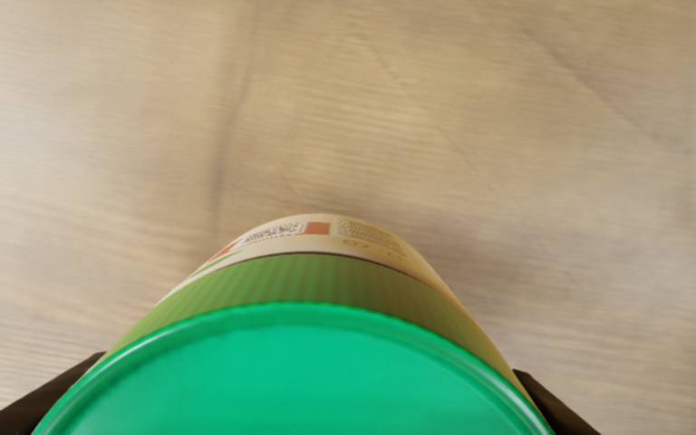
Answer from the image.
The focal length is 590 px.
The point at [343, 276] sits 7.2 centimetres from the camera.
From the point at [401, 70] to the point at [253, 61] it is 4.3 centimetres.
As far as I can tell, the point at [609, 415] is 18.7 centimetres from the camera.
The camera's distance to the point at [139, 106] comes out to 17.0 centimetres.
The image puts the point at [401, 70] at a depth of 17.1 centimetres.
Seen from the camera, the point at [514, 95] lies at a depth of 17.3 centimetres.
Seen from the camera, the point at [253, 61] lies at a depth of 16.9 centimetres.
